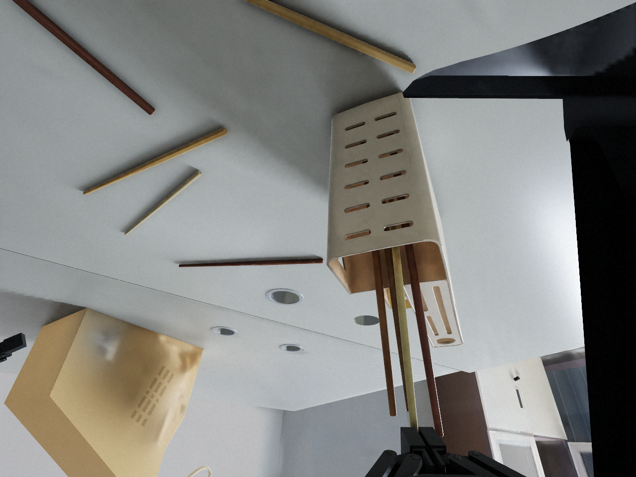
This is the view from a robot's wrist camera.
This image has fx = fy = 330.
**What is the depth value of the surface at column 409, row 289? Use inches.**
10.0 in.

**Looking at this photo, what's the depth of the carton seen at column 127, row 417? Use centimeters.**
75.4 cm.

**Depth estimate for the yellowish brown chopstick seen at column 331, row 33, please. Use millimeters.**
256 mm.

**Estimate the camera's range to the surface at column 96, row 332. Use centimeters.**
75.7 cm.

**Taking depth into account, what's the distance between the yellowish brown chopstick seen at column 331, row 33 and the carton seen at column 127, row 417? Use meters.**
0.872 m.

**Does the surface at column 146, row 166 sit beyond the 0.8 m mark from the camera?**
No.

